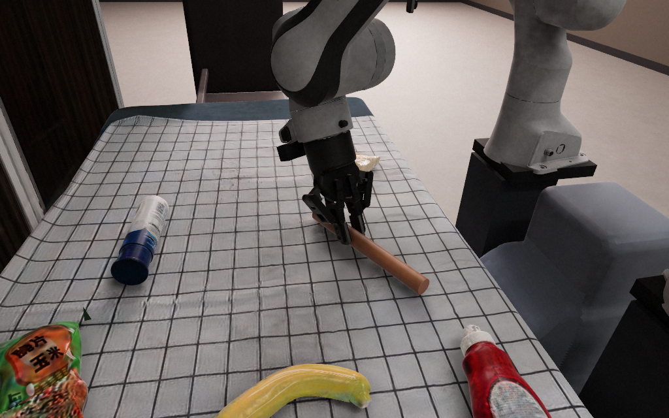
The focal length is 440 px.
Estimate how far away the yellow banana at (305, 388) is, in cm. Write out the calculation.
Physical span ≈ 13.8 cm
Edge pixels: (239, 395), (368, 382)
Apparent span = √((368 - 239)² + (395 - 382)²) = 130 px
Depth = focal length · physical span / apparent span = 440 · 13.8 / 130 = 46.7 cm
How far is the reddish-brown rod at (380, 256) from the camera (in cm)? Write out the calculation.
Physical span ≈ 14.5 cm
Edge pixels: (350, 236), (426, 288)
Apparent span = √((426 - 350)² + (288 - 236)²) = 92 px
Depth = focal length · physical span / apparent span = 440 · 14.5 / 92 = 69.3 cm
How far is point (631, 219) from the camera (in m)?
0.78
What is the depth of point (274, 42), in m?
0.50
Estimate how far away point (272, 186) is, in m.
0.88
